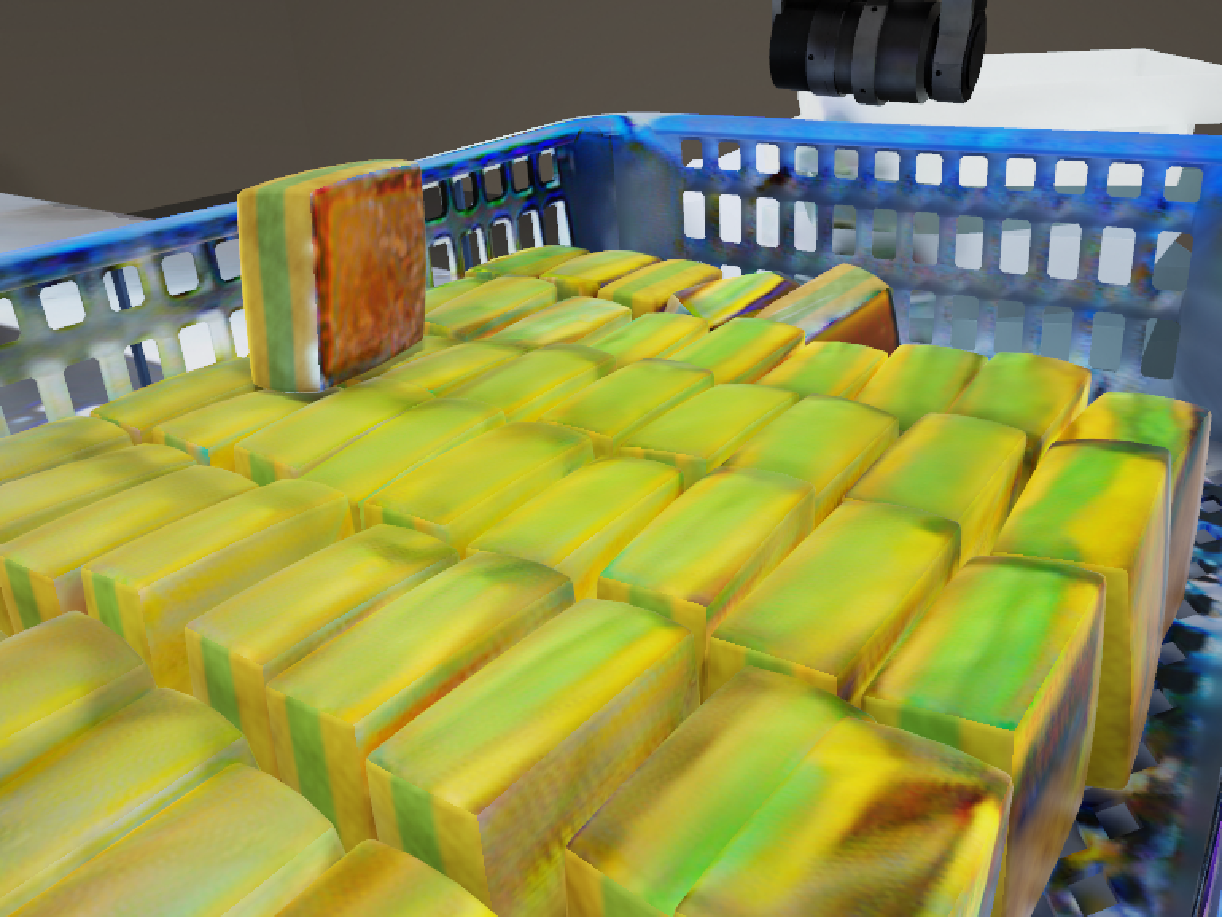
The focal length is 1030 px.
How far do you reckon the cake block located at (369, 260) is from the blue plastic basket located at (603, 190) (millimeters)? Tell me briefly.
roughly 284 millimetres
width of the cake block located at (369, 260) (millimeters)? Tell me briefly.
Best guess: 77 millimetres.
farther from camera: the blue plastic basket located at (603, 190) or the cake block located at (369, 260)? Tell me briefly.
The farther one is the blue plastic basket.
